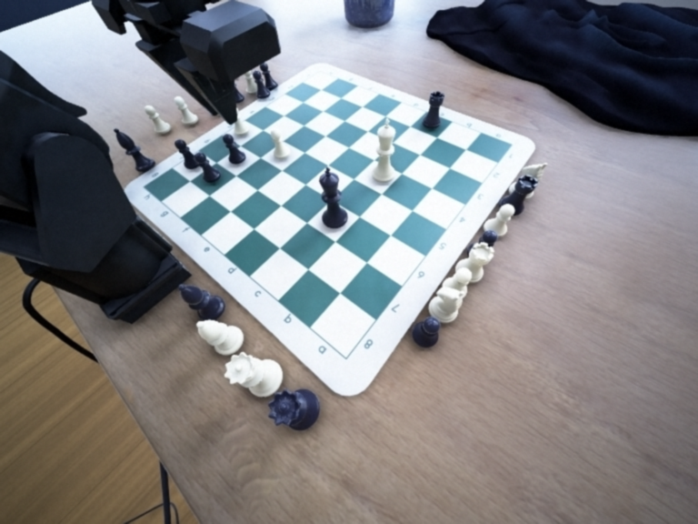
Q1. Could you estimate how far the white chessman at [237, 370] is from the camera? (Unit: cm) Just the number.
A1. 15.9

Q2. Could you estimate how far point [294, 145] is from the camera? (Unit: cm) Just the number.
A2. 33.8

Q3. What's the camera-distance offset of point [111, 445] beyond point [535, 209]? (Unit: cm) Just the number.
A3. 56.8

